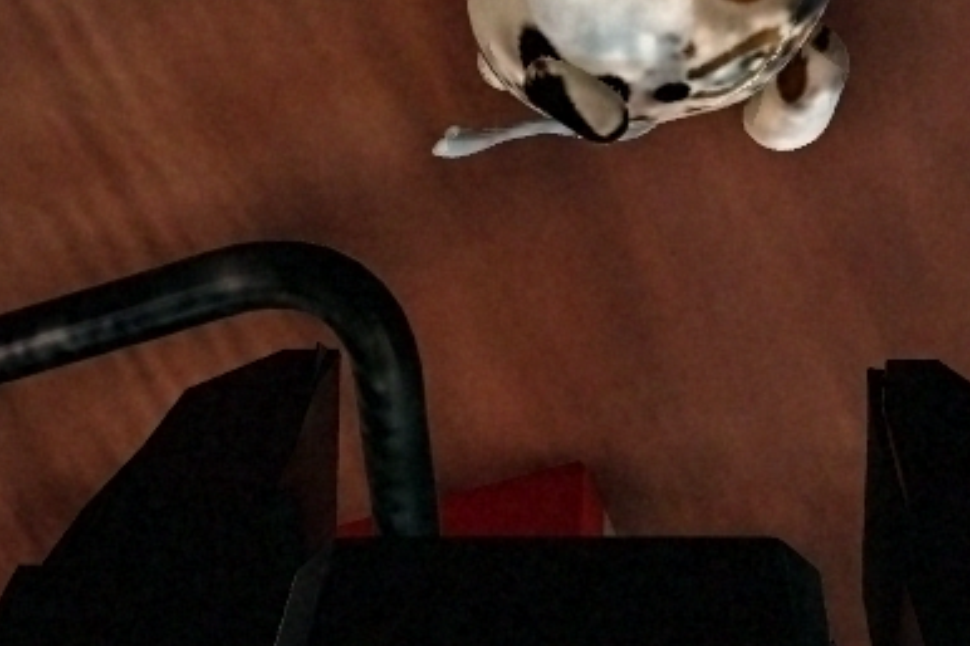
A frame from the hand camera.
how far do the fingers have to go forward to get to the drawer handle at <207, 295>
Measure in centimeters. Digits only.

3.0

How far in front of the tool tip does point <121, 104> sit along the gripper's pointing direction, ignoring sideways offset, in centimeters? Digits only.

6.7

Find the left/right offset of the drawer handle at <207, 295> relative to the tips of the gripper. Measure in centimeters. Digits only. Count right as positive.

-4.6

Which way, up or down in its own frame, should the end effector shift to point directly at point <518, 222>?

down

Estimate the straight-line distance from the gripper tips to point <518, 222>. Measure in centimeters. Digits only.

6.9

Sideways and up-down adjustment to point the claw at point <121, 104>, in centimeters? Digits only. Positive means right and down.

-6.6, -0.6

